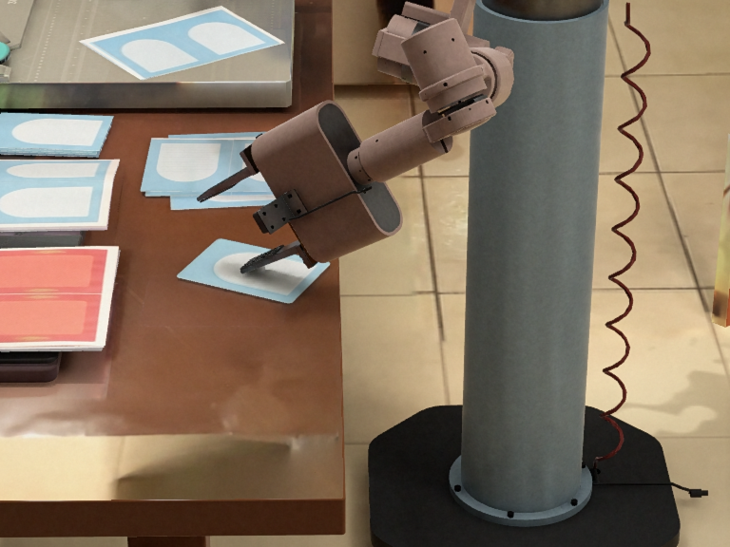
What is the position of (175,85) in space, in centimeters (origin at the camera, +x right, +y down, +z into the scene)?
(-23.1, -22.8, 268.9)

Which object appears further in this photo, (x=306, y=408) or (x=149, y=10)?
(x=149, y=10)

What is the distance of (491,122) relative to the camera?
9.544 ft

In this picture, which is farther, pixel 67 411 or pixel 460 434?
pixel 460 434

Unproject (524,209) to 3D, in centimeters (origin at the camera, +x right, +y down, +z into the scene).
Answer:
(21.2, -8.5, 294.3)

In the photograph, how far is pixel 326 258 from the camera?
7.469 feet

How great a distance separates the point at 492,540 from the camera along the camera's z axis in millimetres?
3141

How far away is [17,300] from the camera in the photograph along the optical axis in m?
2.232

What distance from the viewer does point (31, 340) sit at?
216.0 cm

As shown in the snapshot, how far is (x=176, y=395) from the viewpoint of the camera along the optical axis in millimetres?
2140

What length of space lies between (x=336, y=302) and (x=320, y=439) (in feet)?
0.849

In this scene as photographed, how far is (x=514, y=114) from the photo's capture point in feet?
9.454

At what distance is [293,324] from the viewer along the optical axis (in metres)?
2.260

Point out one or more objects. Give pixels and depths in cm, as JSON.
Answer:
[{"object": "blue double arch card", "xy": [188, 166], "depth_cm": 256.6}]

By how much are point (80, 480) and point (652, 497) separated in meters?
1.406

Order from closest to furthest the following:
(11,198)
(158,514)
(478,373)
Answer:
(158,514) < (11,198) < (478,373)

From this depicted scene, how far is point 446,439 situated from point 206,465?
1365mm

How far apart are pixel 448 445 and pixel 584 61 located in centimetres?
74.9
